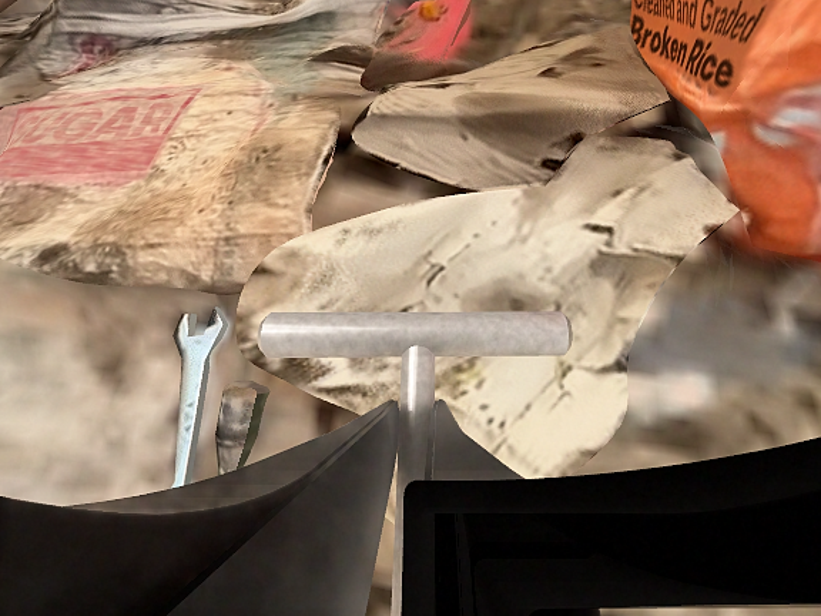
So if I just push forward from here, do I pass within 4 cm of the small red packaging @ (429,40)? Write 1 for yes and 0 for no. 0
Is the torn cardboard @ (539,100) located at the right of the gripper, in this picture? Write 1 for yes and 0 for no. 1
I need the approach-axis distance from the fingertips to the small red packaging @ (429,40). about 31.9 cm
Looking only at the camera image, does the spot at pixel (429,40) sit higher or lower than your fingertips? higher
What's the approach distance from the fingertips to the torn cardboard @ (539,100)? about 17.8 cm
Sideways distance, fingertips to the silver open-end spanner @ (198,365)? 13.9 cm left
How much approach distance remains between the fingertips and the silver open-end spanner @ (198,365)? about 8.2 cm
